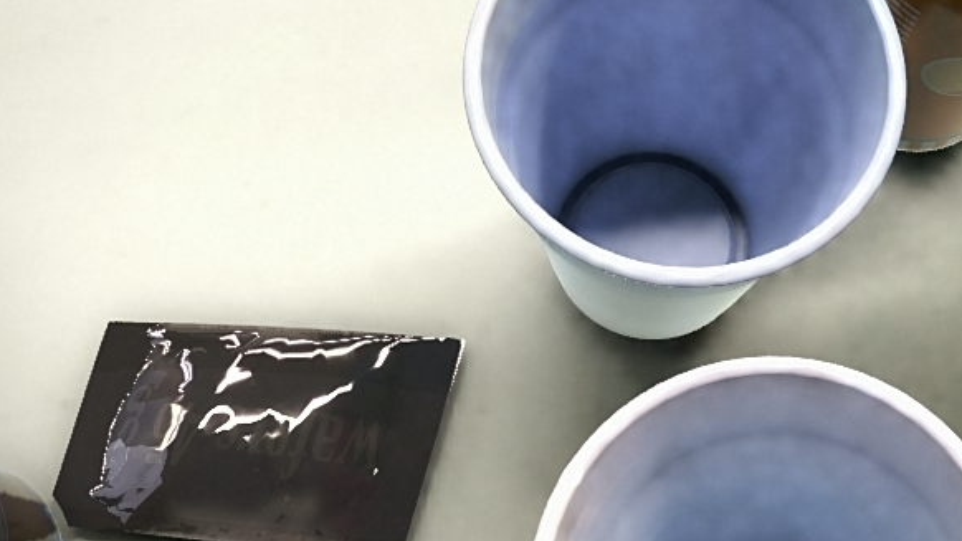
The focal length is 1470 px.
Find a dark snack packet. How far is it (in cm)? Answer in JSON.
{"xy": [265, 455], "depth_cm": 37.9}
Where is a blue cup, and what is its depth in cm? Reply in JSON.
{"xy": [609, 70], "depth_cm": 37.8}
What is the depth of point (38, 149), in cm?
41.8
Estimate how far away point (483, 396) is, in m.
0.40
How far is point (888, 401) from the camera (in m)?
0.28
